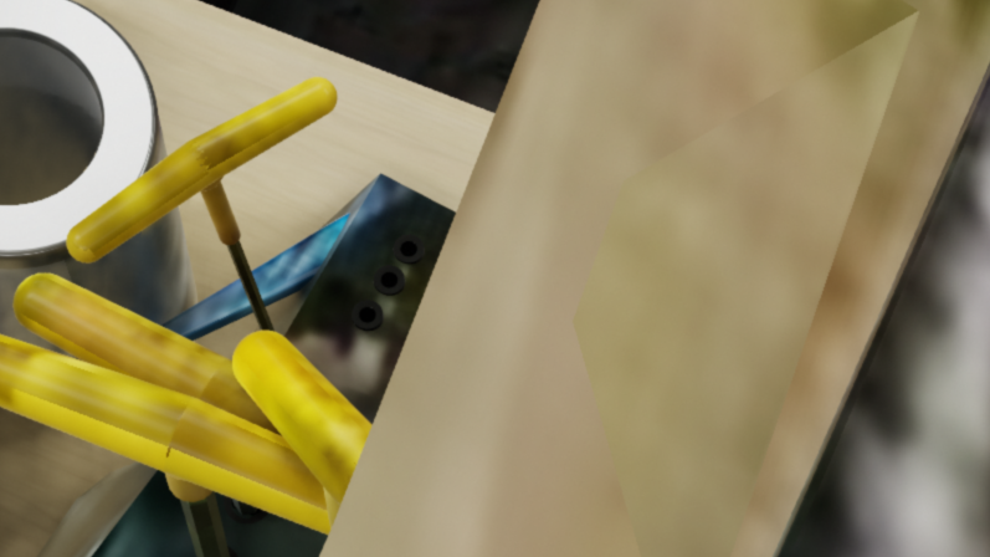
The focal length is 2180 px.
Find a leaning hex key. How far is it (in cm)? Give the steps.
Location: (288, 382)
Endpoints: (282, 436), (345, 397)
Span in pixels = √((345 - 282)² + (436 - 397)²) = 74 px
Real span ≈ 1.9 cm
Depth = focal length · real span / span in pixels = 2180 · 1.9 / 74 = 56.0 cm
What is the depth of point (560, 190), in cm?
45.9
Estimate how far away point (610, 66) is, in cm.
47.2
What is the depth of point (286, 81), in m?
0.84
